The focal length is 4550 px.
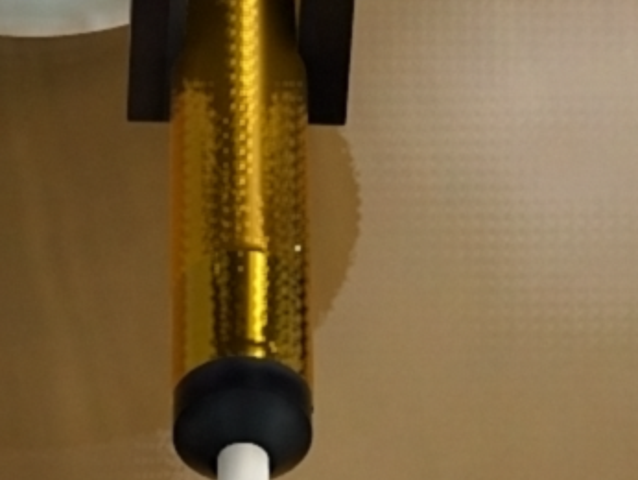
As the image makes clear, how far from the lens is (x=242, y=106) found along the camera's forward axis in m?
0.615

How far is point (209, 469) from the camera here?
583 millimetres

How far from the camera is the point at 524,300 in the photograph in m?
0.764

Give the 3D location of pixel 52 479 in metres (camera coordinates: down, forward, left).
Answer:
(0.038, 0.731, 0.043)

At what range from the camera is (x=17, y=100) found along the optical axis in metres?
0.790

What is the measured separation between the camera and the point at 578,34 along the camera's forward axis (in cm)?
80.9

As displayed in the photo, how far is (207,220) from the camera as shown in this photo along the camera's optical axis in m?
0.600

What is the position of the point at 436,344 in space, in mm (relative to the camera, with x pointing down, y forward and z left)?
(17, 756, -19)

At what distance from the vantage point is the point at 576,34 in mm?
809

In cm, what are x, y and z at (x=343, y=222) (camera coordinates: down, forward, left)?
(-0.3, 77.4, -0.4)

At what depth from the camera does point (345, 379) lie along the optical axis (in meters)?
0.749

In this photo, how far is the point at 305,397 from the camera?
0.584 metres
